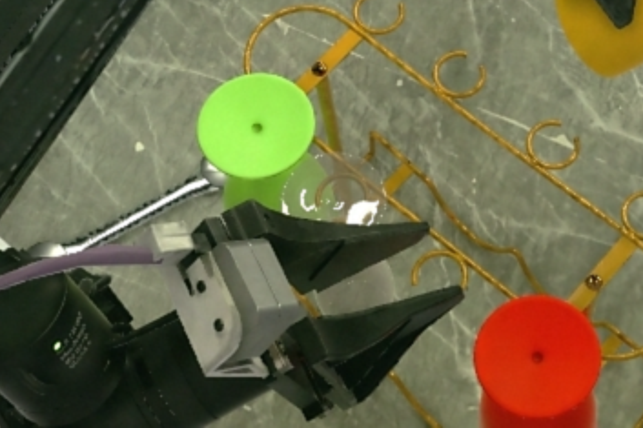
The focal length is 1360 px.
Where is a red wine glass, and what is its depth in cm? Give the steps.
Position in the image: (534, 385)
Edge pixels: (473, 361), (600, 361)
Apparent size = 600 - 473 = 127 px
True size ≈ 7.5 cm
Depth = focal length · true size / apparent size = 1360 · 7.5 / 127 = 80.3 cm
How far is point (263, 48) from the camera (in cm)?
129.0
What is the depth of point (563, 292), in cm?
118.4
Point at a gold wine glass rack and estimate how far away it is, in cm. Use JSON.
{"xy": [587, 297], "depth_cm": 83.2}
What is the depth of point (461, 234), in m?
1.21
